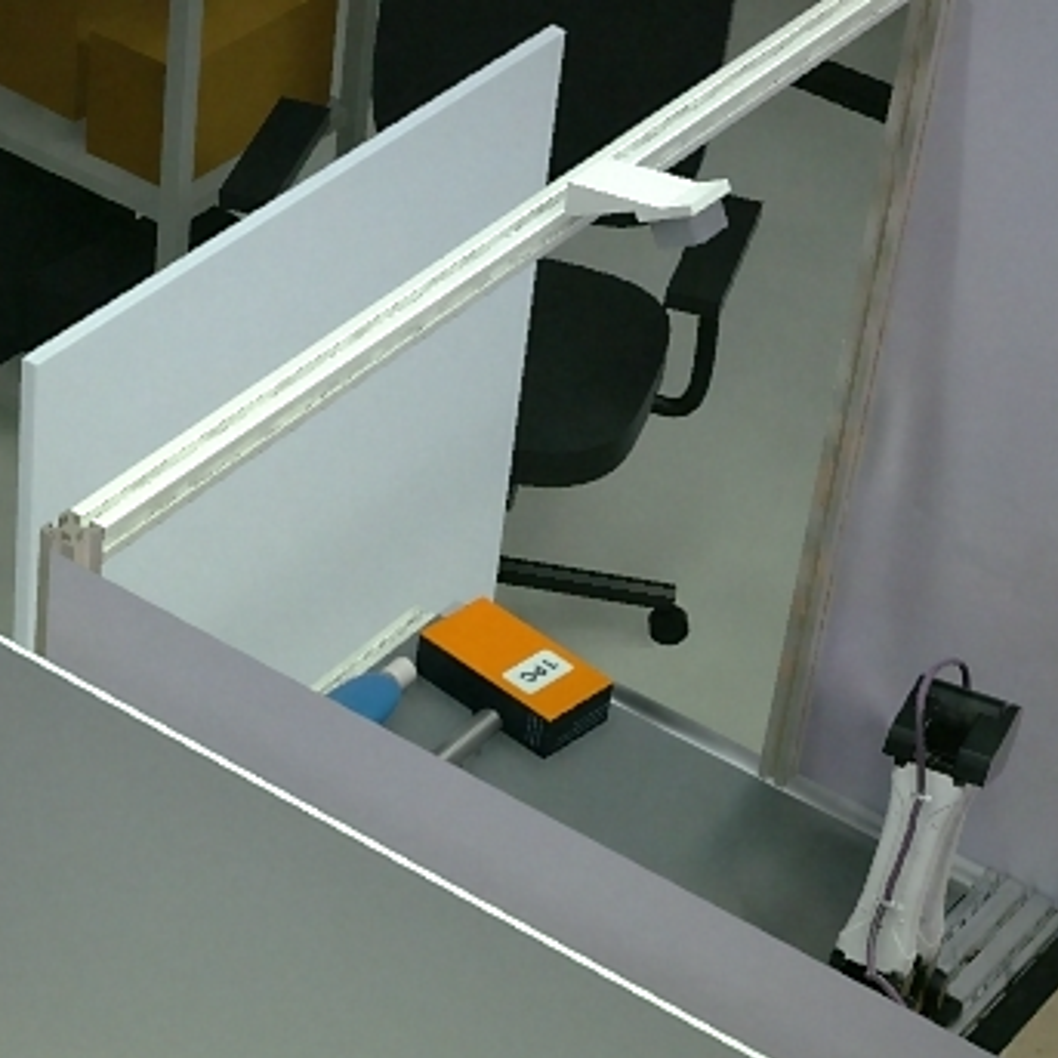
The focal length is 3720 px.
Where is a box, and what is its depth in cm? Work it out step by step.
Pixel: (544, 707)
Opposite edges: (431, 623), (591, 729)
Size in pixels = sqrt((591 - 431)**2 + (729 - 623)**2) = 192 px
True size ~ 19.5 cm
Depth = focal length * true size / size in pixels = 3720 * 19.5 / 192 = 377.8 cm
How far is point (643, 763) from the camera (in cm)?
371.2
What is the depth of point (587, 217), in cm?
277.2
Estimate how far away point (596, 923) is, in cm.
220.2
